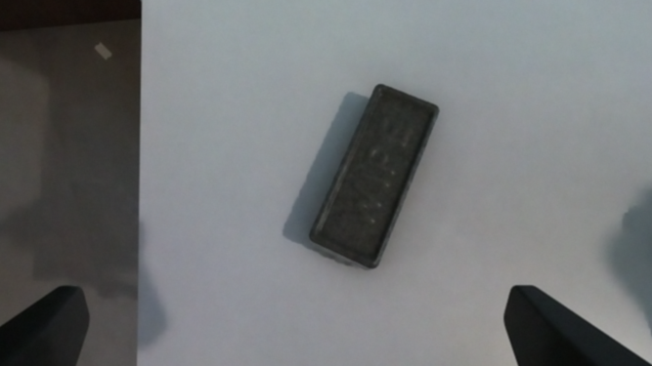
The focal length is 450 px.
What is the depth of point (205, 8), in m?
0.389
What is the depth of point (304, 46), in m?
0.375
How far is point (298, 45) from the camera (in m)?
0.375
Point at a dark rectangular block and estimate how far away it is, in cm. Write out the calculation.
Position in the image: (353, 230)
Edges: (340, 258), (407, 93)
Size in pixels = √((407 - 340)² + (258 - 93)²) = 178 px
Physical size ≈ 12.7 cm
Depth = focal length · physical size / size in pixels = 450 · 12.7 / 178 = 32.1 cm
